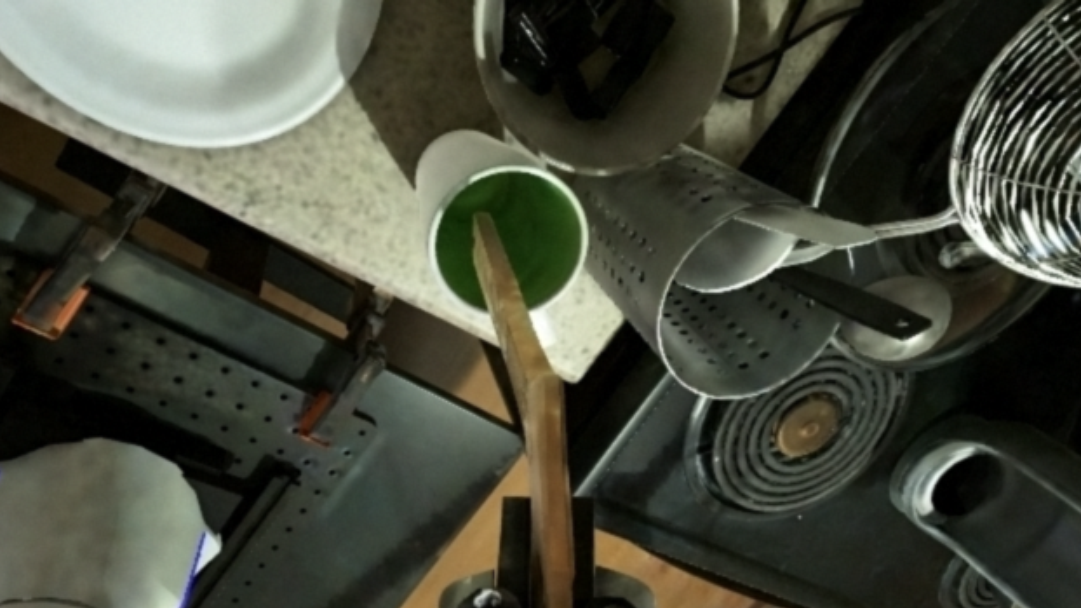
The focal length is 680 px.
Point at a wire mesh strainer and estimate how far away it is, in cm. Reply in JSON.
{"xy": [1000, 256], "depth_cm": 32.5}
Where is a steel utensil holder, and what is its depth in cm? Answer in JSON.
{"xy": [681, 218], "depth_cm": 36.8}
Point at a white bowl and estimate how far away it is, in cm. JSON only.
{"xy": [686, 89], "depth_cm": 43.3}
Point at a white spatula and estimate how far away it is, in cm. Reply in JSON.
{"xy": [803, 227], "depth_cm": 32.8}
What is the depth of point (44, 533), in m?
0.44
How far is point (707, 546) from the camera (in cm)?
66.7
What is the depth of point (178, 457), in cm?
54.7
